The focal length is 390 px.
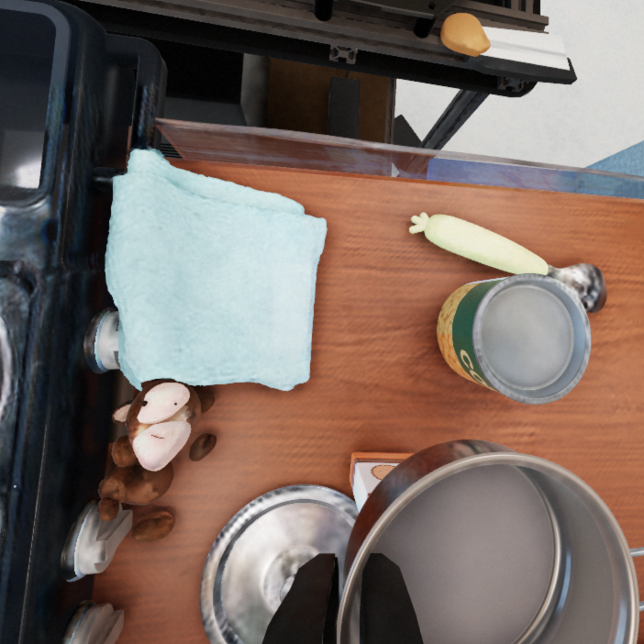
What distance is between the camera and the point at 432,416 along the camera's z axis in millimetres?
246

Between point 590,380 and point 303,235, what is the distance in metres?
0.21

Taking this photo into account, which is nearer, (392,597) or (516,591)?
(392,597)

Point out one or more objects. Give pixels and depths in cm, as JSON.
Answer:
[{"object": "light turquoise cloth", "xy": [226, 306], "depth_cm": 22.0}, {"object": "spoon", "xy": [508, 252], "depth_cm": 22.7}]

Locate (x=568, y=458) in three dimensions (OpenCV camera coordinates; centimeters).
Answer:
(16.3, 8.7, 25.1)

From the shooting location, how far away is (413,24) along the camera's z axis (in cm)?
23.8

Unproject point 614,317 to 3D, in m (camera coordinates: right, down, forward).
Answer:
(0.205, -0.004, 0.250)

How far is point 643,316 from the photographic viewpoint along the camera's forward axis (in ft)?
0.82

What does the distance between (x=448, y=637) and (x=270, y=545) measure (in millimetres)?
114

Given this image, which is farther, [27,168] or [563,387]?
[27,168]

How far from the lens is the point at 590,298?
0.23 metres

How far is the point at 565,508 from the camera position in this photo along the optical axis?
14.8 centimetres

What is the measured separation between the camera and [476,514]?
0.499 ft

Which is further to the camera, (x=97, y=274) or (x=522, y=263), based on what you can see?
(x=522, y=263)

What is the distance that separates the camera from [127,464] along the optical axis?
21.7 cm

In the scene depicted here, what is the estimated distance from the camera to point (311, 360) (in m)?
0.24

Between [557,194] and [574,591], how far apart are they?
0.22 m

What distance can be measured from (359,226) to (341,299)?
0.157ft
